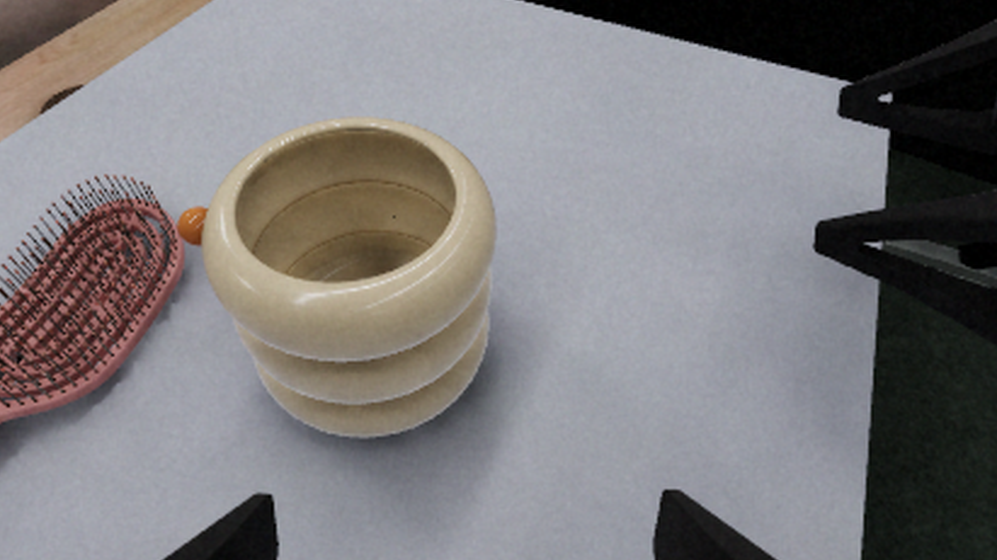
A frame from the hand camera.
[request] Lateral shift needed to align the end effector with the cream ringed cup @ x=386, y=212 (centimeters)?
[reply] 3.9 cm to the left, approximately.
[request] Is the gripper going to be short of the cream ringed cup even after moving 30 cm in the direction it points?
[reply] No.
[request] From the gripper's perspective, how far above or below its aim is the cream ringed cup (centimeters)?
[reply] Around 0.5 cm up, I think.
